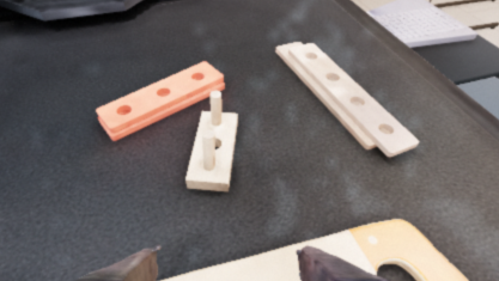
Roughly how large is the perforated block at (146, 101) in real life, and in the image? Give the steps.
True span ~ 10.8 cm
Edge pixels: (103, 122), (216, 70)
Apparent span = sqrt((216 - 103)**2 + (122 - 70)**2) = 124 px
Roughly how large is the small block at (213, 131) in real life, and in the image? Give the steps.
True span ~ 7.0 cm
Edge pixels: (206, 189), (219, 91)
Apparent span = sqrt((219 - 206)**2 + (189 - 91)**2) = 99 px
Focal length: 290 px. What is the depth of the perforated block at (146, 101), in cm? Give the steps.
Distance from the camera = focal length * true span / apparent span = 290 * 10.8 / 124 = 25.3 cm
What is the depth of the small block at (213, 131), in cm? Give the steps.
Distance from the camera = focal length * true span / apparent span = 290 * 7.0 / 99 = 20.5 cm
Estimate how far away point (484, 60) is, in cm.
75.3
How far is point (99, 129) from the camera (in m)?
0.234
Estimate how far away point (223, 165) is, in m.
0.200
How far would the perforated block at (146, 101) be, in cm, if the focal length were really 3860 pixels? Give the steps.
Distance from the camera = focal length * true span / apparent span = 3860 * 10.8 / 124 = 336.2 cm
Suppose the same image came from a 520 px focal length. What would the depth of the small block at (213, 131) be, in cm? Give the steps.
Distance from the camera = focal length * true span / apparent span = 520 * 7.0 / 99 = 36.8 cm
